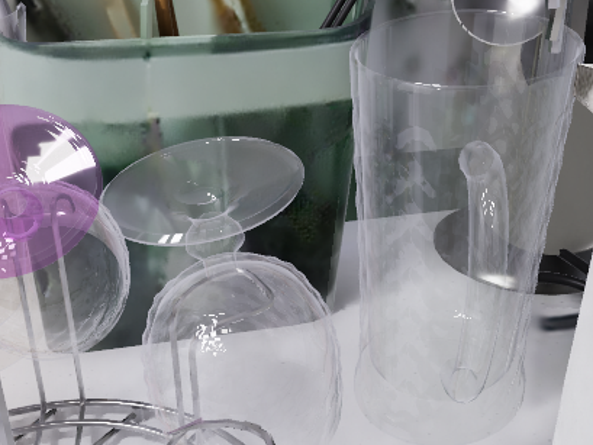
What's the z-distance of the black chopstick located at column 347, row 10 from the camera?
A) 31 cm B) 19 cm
A

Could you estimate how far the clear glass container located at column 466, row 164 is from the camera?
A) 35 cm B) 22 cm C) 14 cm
B

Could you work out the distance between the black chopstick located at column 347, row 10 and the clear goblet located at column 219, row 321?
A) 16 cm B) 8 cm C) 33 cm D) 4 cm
A

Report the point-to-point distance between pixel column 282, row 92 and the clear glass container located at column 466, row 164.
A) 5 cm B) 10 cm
B

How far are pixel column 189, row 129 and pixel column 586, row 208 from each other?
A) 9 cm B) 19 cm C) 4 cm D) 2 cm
B

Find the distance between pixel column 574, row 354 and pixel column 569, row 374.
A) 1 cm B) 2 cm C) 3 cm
A

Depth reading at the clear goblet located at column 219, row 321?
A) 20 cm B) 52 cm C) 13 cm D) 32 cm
A

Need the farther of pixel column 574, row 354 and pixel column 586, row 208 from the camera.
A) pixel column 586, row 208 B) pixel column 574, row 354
A

